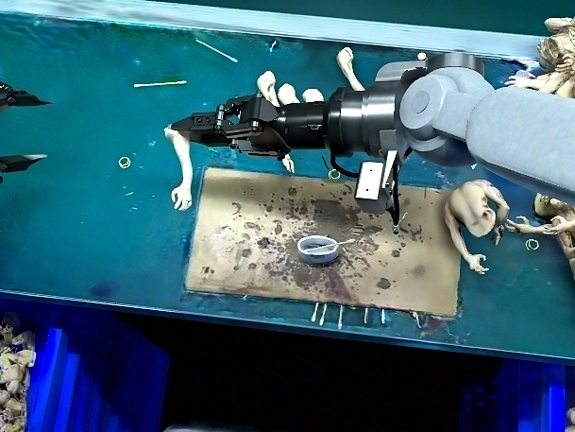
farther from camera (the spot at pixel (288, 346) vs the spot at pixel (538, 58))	The spot at pixel (288, 346)
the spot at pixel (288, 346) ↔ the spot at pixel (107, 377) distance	18.7 inches
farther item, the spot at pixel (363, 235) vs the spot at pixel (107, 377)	The spot at pixel (107, 377)
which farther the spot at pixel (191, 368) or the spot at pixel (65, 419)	The spot at pixel (191, 368)
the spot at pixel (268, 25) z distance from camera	38.7 inches
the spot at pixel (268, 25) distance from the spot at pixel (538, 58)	14.3 inches
